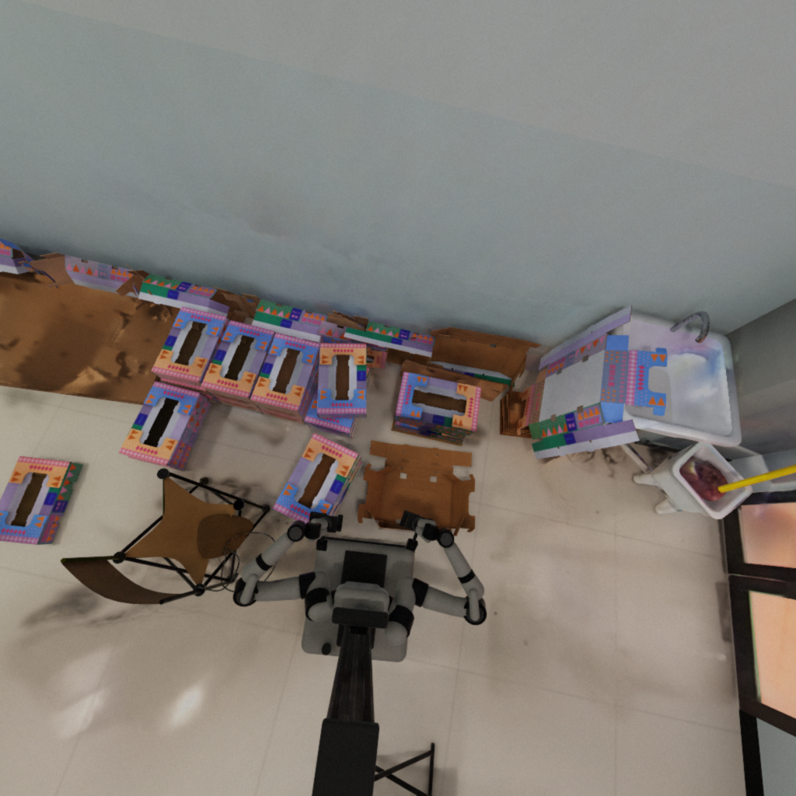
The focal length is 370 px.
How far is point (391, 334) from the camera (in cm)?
205.3
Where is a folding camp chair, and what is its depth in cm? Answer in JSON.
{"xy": [178, 536], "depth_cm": 159.5}
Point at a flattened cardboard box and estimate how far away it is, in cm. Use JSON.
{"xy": [381, 492], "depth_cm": 201.5}
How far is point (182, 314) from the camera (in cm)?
196.6
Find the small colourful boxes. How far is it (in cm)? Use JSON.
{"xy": [178, 412], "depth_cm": 188.2}
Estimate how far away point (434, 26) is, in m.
0.876
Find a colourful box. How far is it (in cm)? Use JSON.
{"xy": [340, 393], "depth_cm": 198.7}
